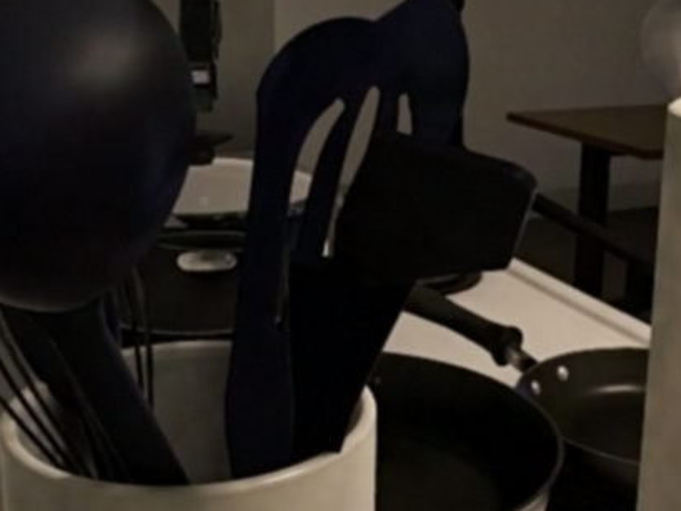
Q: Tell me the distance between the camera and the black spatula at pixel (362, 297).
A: About 0.287 meters from the camera.
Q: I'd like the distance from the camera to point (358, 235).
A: Looks like 0.265 meters.
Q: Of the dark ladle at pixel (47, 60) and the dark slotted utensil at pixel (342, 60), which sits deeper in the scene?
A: The dark slotted utensil, it's more distant.
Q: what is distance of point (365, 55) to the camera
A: Approximately 0.365 meters.
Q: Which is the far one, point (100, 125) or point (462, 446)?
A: Probably point (462, 446).
